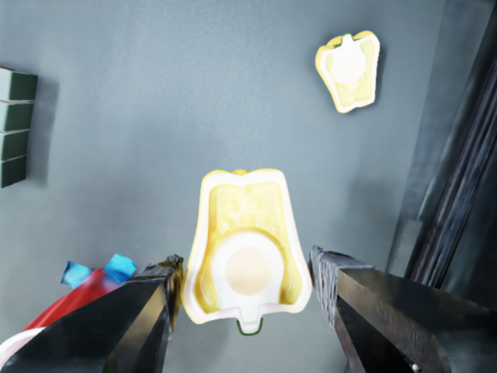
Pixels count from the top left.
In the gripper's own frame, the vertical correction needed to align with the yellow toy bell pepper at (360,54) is 2.4 in up.
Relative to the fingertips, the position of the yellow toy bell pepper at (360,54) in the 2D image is higher.
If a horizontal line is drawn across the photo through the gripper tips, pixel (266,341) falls below it.
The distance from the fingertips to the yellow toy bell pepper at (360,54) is 8.2 in.
